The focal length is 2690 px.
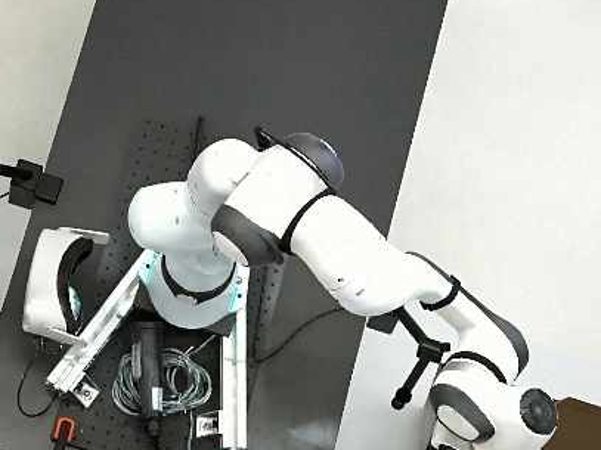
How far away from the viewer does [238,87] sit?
4.685 m

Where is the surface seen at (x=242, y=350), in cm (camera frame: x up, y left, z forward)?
(-20.8, 9.5, 446.1)

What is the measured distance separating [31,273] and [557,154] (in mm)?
1524

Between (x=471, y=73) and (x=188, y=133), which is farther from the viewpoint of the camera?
(x=471, y=73)

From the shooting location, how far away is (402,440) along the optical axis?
5.245 metres

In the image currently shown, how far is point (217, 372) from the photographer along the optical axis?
4.486 meters

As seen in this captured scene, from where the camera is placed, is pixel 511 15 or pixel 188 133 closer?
pixel 188 133

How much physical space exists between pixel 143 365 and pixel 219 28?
660 mm

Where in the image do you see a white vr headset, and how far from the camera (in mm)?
(52, 282), 4340 mm

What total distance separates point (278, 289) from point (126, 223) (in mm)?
281

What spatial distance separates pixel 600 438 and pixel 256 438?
65.1cm

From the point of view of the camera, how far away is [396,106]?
471.4 cm

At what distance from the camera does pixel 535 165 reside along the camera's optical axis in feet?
18.019

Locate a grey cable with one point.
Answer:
(172, 354)

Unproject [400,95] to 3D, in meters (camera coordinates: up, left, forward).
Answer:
(0.228, -0.176, 4.724)

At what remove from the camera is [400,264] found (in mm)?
3810

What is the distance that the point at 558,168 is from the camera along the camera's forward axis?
5.497 meters

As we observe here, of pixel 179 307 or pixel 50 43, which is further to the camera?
pixel 50 43

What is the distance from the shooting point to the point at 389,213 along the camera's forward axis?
464.1cm
